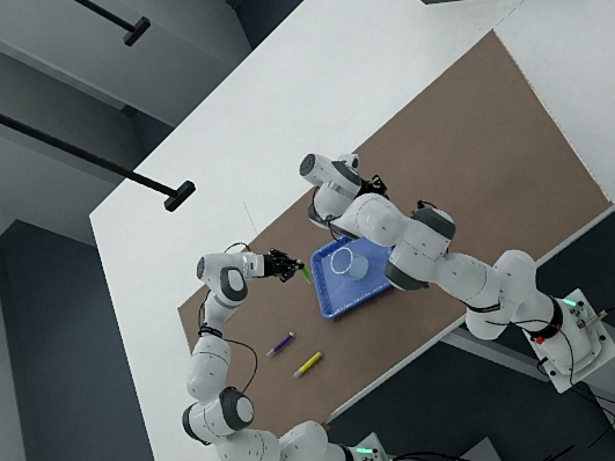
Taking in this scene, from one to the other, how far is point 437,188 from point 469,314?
66.7 centimetres

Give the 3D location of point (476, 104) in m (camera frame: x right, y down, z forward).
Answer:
(0.542, -0.403, 3.152)

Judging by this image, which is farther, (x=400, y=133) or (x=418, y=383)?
(x=418, y=383)

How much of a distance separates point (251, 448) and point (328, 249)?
0.864 meters

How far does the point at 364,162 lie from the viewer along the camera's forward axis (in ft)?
11.146

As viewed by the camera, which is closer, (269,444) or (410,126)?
(269,444)

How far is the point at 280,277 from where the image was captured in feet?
9.971

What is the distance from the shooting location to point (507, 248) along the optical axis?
2.915 m

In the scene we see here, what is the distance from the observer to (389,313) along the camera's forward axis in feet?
10.266

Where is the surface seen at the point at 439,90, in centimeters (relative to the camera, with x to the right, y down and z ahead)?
(43.9, -46.5, 327.2)

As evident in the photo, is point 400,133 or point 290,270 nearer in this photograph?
point 290,270

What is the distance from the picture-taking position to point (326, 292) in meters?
3.324

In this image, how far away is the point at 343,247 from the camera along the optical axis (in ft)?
10.952

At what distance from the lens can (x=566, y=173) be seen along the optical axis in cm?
286.1

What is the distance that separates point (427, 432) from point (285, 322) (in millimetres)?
806

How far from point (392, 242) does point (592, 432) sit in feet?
4.526

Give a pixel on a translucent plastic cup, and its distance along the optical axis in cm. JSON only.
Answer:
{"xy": [351, 263], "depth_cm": 316.7}

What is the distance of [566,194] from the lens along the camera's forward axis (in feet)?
9.317
